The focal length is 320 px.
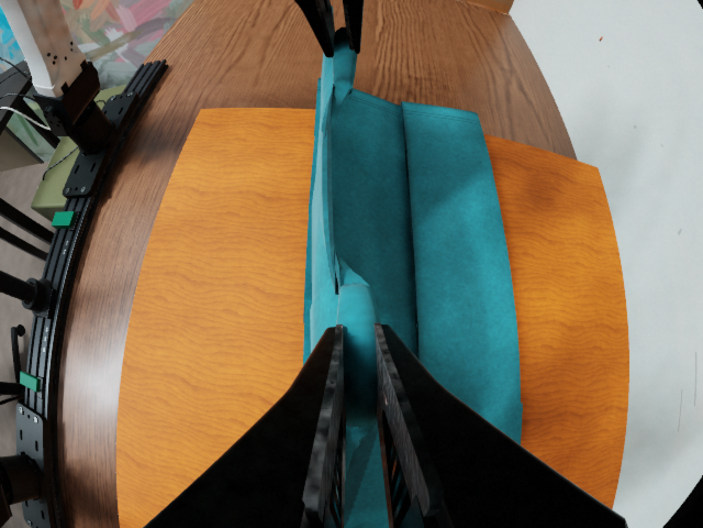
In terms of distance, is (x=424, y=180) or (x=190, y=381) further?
(x=424, y=180)

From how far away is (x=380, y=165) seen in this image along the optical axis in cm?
24.9

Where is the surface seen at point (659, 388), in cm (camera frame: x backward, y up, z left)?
(-21.8, -14.3, -35.4)

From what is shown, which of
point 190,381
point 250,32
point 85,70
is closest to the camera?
point 190,381

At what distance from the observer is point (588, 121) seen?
1.226ft

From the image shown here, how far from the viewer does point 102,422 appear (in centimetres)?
26.1

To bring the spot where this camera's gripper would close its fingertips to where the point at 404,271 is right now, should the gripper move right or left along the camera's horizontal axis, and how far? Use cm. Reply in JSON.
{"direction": "right", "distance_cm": 3.7}

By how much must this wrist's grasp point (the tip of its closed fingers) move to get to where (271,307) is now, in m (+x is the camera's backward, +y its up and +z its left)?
(-0.136, -0.009, 0.061)

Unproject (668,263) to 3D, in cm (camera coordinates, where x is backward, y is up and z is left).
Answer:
(-23.4, 0.1, -36.7)

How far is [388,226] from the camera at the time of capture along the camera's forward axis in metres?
0.234

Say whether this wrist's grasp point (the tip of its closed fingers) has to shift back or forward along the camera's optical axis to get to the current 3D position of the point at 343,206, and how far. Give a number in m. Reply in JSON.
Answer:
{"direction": "forward", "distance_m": 0.129}

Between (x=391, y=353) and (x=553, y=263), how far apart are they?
253 mm

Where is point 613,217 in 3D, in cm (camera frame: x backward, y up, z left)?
(-33.4, 6.6, -36.9)

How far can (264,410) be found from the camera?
202mm

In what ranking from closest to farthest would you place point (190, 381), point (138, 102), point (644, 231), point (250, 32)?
point (190, 381) → point (644, 231) → point (138, 102) → point (250, 32)

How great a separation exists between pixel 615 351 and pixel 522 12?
0.767 m

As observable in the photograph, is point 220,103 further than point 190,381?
Yes

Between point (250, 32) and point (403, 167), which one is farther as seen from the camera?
point (250, 32)

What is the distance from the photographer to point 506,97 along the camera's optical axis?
444 mm

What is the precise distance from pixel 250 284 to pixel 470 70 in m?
0.513

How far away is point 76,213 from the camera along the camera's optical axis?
316 mm

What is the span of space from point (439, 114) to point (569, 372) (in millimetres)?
270

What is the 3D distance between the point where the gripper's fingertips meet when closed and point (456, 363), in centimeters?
14.8

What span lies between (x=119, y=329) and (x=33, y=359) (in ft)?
0.540

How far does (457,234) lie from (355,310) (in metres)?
0.180

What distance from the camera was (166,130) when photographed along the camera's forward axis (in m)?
0.392

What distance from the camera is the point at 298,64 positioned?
442mm
